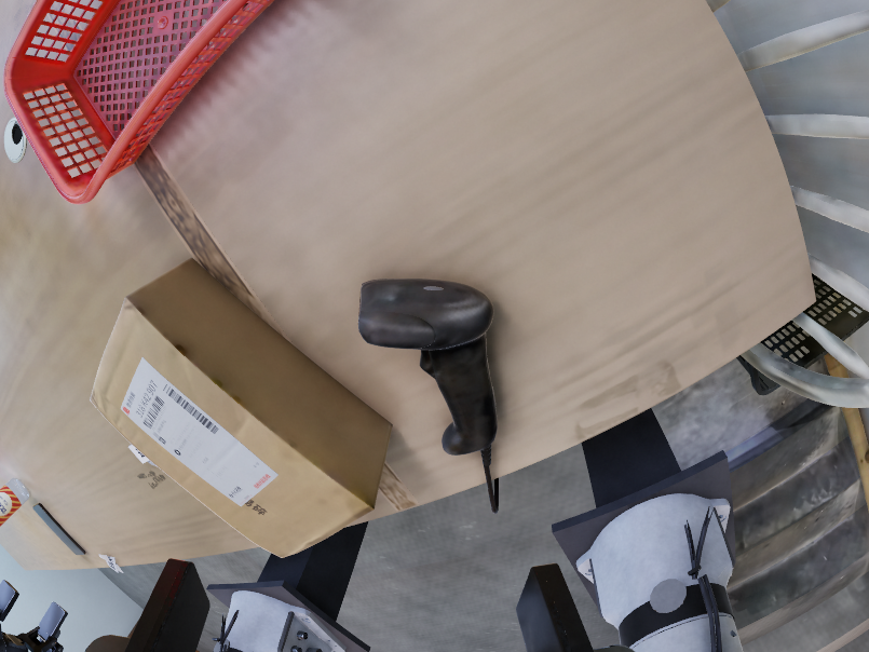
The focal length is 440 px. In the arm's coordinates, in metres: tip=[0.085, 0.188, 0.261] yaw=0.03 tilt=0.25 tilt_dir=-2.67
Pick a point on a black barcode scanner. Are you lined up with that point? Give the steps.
Black barcode scanner: pixel (435, 304)
Spot straight below the gripper: (433, 309)
Error right in the picture ≈ 0.000 m
Error up in the picture ≈ 0.002 m
Picture right, in the arm's axes = (cos(yaw), sin(yaw)) = (cos(0.03), sin(0.03)) = (1.000, 0.030)
Picture up, in the arm's axes = (-sin(yaw), cos(yaw)) = (-0.030, 1.000)
Move = error right · picture right + error up · picture up = 0.000 · (1.000, 0.030) + 0.002 · (-0.030, 1.000) = (0.000, 0.002) m
Goal = tip + move = (0.085, 0.188) + (0.000, 0.002) = (0.085, 0.190) m
Length of the move = √(0.000² + 0.002²) = 0.002 m
Lined up (within 0.02 m)? 0.002 < 0.02, so yes
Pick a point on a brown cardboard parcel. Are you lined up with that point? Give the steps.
Brown cardboard parcel: pixel (175, 347)
Spot straight below the gripper: (433, 309)
Error right in the picture ≈ -0.171 m
Error up in the picture ≈ -0.029 m
Picture right, in the arm's axes = (cos(yaw), sin(yaw)) = (cos(0.03), sin(0.03)) = (1.000, 0.030)
Picture up, in the arm's axes = (-sin(yaw), cos(yaw)) = (-0.030, 1.000)
Move = error right · picture right + error up · picture up = -0.171 · (1.000, 0.030) + (-0.029) · (-0.030, 1.000) = (-0.170, -0.034) m
Goal = tip + move = (0.085, 0.188) + (-0.170, -0.034) = (-0.085, 0.154) m
Length of the move = √((-0.170)² + (-0.034)²) = 0.173 m
Lined up (within 0.02 m)? 0.173 ≥ 0.02, so no
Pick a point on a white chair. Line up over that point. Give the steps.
White chair: pixel (784, 46)
Spot straight below the gripper: (433, 309)
Error right in the picture ≈ 0.249 m
Error up in the picture ≈ 0.209 m
Picture right, in the arm's axes = (cos(yaw), sin(yaw)) = (cos(0.03), sin(0.03)) = (1.000, 0.030)
Picture up, in the arm's axes = (-sin(yaw), cos(yaw)) = (-0.030, 1.000)
Move = error right · picture right + error up · picture up = 0.249 · (1.000, 0.030) + 0.209 · (-0.030, 1.000) = (0.243, 0.216) m
Goal = tip + move = (0.085, 0.188) + (0.243, 0.216) = (0.328, 0.404) m
Length of the move = √(0.243² + 0.216²) = 0.325 m
Lined up to begin with (within 0.02 m)? 0.325 ≥ 0.02, so no
